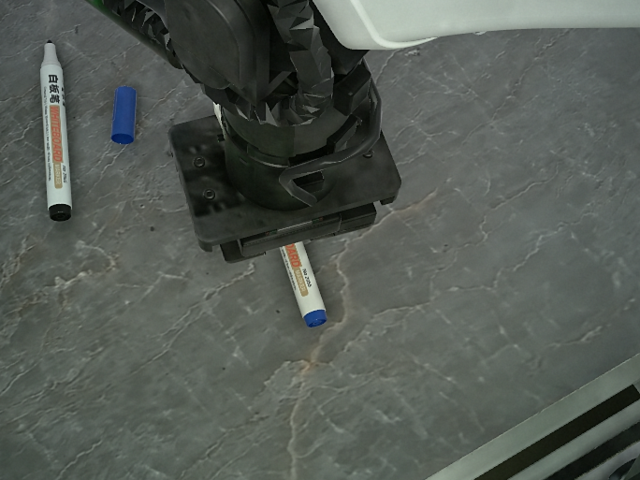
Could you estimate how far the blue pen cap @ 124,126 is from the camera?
Close to 21.7 inches.

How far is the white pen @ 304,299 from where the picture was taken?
Around 20.2 inches.

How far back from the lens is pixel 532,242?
It's roughly 21.6 inches from the lens.

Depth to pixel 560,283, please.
It's roughly 21.3 inches from the lens.

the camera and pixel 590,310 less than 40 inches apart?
yes

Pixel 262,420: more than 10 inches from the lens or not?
yes

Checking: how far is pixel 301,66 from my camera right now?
About 10.2 inches from the camera.

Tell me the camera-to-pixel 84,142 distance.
22.1 inches or so.

